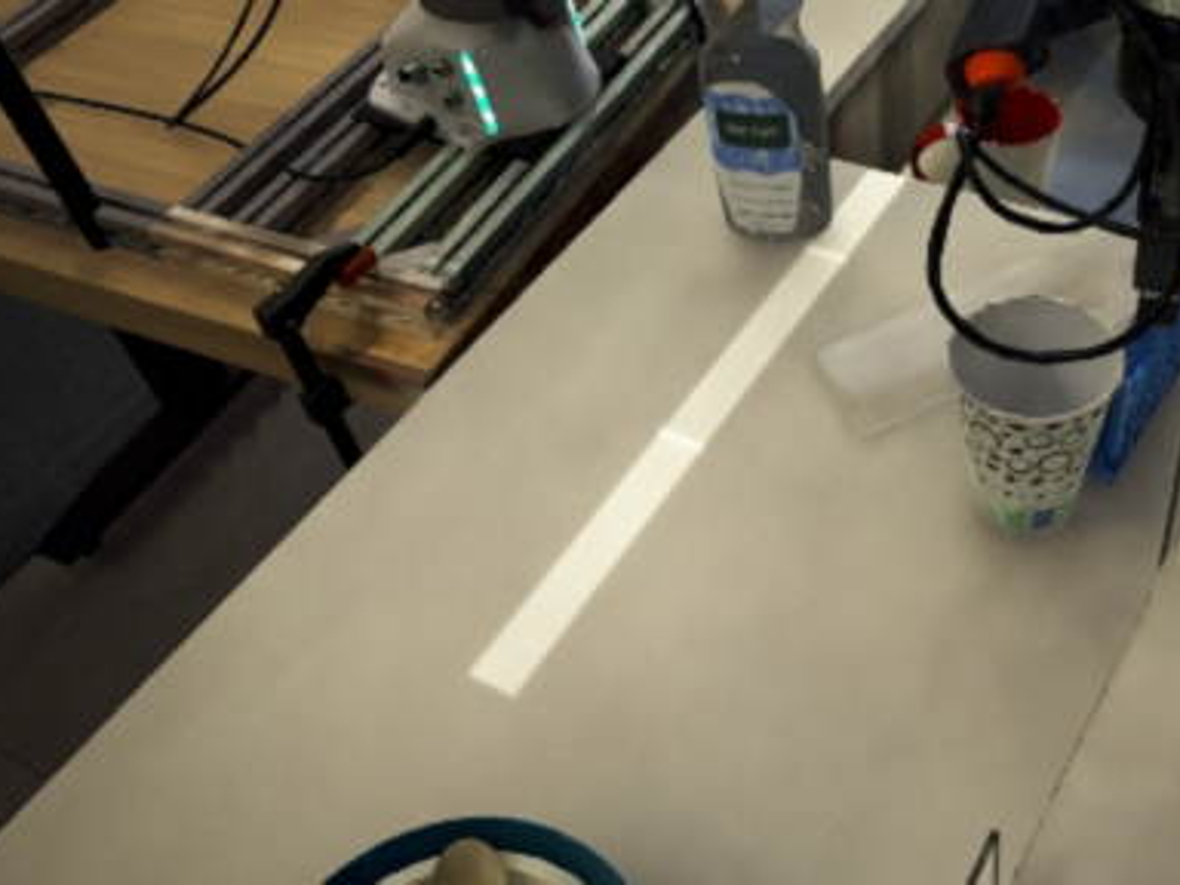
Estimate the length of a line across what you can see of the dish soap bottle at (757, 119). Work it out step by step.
True size ~ 7.9 cm
Opposite edges: (707, 126), (826, 111)
Size in the image = sqrt((826 - 707)**2 + (126 - 111)**2) = 120 px
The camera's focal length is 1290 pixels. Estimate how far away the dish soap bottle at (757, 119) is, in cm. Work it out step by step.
Distance from the camera = focal length * true size / size in the image = 1290 * 7.9 / 120 = 84.9 cm
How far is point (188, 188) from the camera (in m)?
1.224
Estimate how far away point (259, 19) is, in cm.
142.7
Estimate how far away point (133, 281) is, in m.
1.138
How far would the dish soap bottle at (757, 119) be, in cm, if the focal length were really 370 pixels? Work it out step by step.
Distance from the camera = focal length * true size / size in the image = 370 * 7.9 / 120 = 24.4 cm
